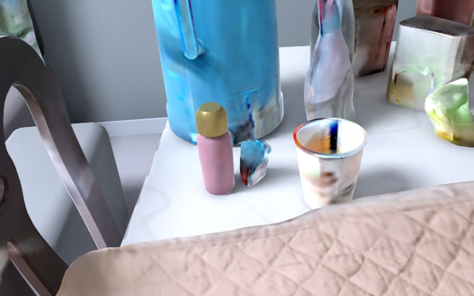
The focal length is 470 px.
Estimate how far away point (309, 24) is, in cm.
196.2
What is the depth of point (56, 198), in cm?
117.1
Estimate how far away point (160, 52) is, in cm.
61.2
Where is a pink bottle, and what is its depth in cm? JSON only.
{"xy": [215, 163], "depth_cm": 51.4}
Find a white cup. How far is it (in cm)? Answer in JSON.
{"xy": [321, 139], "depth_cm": 51.9}
